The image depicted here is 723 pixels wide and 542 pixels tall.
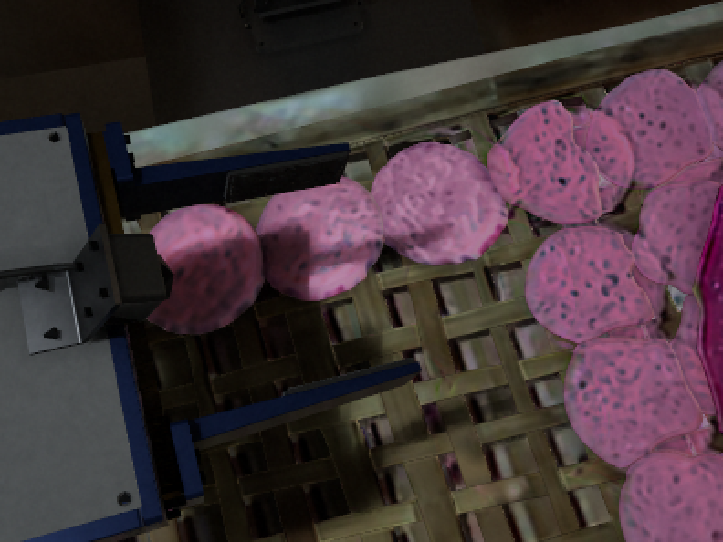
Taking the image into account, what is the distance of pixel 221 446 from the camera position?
43.4 cm

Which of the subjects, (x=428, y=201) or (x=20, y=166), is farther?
(x=428, y=201)

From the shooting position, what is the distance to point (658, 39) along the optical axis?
482mm

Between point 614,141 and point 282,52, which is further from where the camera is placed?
point 282,52

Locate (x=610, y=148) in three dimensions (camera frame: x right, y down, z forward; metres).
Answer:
(0.154, -0.076, 0.462)

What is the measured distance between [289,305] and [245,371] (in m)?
0.05

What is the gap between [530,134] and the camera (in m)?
0.47

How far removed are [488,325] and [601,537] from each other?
131 mm

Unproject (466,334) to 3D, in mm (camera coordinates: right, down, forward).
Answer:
(62, 38, 441)

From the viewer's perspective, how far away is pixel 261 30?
114.7 cm

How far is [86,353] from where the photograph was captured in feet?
0.81

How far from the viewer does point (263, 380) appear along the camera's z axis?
0.44 m

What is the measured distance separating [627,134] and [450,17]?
0.76 m

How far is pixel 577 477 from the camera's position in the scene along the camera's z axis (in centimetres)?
41.5

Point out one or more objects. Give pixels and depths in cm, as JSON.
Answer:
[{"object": "pink disc", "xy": [448, 214], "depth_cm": 45.6}]

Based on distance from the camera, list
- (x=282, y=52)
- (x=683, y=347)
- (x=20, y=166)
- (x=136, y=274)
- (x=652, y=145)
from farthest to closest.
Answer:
(x=282, y=52) > (x=652, y=145) > (x=683, y=347) > (x=20, y=166) > (x=136, y=274)

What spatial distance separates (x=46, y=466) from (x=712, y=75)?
0.44 m

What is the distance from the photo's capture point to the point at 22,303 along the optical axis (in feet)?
0.81
